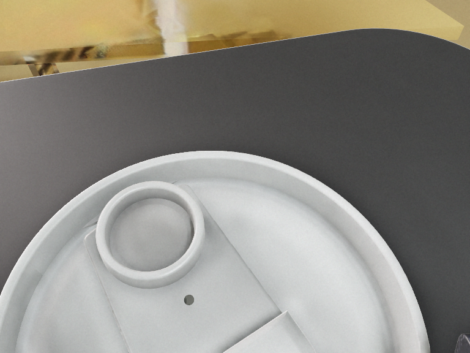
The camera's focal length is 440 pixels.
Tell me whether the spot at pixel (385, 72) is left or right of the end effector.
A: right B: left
A

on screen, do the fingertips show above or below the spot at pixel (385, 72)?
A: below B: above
A

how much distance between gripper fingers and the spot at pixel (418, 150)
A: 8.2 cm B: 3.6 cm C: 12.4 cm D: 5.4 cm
A

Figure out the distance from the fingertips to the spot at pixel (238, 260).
1.2 cm.

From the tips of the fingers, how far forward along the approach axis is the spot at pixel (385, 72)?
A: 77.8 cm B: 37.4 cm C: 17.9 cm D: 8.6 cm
D

